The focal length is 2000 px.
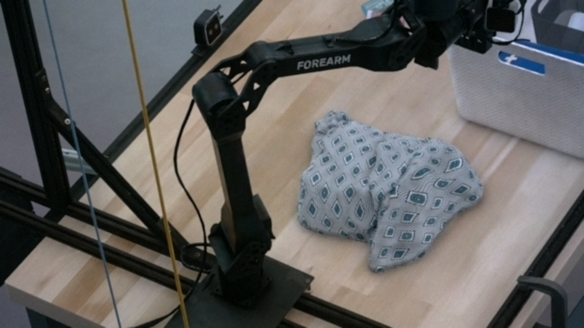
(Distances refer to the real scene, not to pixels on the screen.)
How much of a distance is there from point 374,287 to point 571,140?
39.8 centimetres

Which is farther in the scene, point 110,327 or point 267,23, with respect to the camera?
point 267,23

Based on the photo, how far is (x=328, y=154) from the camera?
309.0 centimetres

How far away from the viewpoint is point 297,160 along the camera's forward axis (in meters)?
3.183

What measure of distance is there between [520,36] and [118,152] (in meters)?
0.694

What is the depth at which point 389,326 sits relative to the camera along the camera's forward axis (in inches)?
113.91

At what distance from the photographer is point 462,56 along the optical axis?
3.092m

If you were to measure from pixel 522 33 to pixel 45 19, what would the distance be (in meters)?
1.757

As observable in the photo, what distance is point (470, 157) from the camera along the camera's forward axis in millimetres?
3148

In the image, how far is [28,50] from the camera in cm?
291.1

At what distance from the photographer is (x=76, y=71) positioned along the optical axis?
4.649m

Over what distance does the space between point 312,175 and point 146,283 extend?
0.300 metres

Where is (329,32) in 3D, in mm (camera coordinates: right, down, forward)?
(64, -223, 3395)

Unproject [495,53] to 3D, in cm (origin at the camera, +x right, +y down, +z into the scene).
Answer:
(30.9, -16.8, 304.3)

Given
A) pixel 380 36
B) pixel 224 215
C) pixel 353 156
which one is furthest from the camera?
pixel 353 156

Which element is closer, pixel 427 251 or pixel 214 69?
pixel 214 69

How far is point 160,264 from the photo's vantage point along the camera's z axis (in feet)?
10.021
